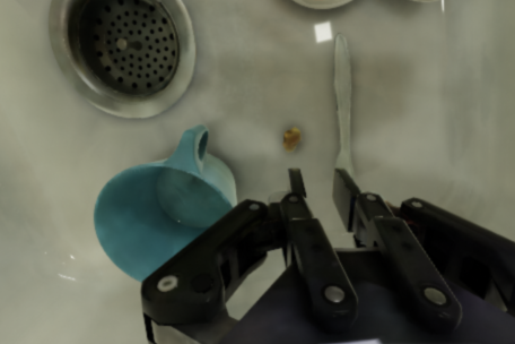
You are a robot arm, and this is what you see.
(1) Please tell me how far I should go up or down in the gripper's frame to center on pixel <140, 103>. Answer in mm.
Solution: up 40 mm
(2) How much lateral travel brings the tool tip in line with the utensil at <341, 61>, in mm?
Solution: right 27 mm
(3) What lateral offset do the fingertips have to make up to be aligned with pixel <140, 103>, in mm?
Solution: left 135 mm
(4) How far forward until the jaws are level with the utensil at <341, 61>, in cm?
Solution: 5.5 cm
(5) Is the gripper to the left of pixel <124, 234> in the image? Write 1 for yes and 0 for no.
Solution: 0
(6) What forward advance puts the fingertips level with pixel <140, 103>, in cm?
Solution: 7.5 cm
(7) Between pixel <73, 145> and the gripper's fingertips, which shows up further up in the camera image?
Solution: pixel <73, 145>
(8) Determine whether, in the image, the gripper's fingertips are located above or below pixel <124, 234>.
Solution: above
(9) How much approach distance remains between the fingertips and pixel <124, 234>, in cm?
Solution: 1.6 cm
